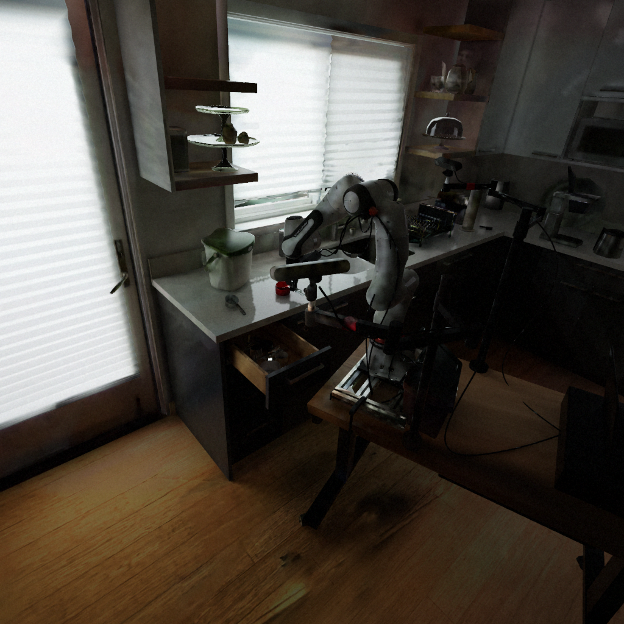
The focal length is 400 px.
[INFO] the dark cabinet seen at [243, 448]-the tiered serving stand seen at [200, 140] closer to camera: the tiered serving stand
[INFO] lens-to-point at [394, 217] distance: 4 ft
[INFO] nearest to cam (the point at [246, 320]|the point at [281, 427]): the point at [246, 320]
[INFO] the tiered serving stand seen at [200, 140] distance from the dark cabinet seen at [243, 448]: 5 ft
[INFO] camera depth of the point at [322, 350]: 5 ft
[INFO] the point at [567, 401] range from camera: 5 ft
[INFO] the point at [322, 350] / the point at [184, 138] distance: 3 ft
